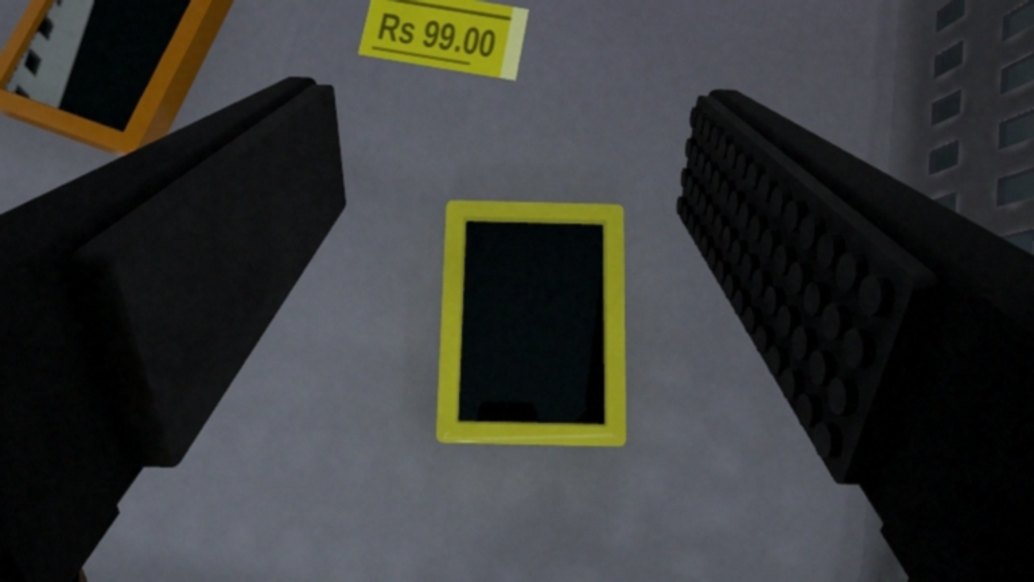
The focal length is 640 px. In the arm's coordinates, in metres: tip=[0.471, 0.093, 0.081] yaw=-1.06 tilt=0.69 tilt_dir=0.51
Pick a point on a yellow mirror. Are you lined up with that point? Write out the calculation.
Yellow mirror: pixel (567, 324)
Where the gripper would land if lowered vertically: (510, 211)
Gap right in the image ≈ 0.013 m
Gap up in the image ≈ -0.024 m
Image right, in the arm's axes = (cos(yaw), sin(yaw)) = (cos(-1.06), sin(-1.06)) = (0.489, -0.872)
Image up, in the arm's axes = (-sin(yaw), cos(yaw)) = (0.872, 0.489)
Move = gap right * image right + gap up * image up = 0.013 * (0.489, -0.872) + (-0.024) * (0.872, 0.489) = (-0.015, -0.023) m
New position = tip + move = (0.471, 0.093) + (-0.015, -0.023) = (0.456, 0.070) m
Length of the move = sqrt((-0.015)^2 + (-0.023)^2) = 0.027 m
Lined up (within 0.02 m)? 0.027 >= 0.02, so no
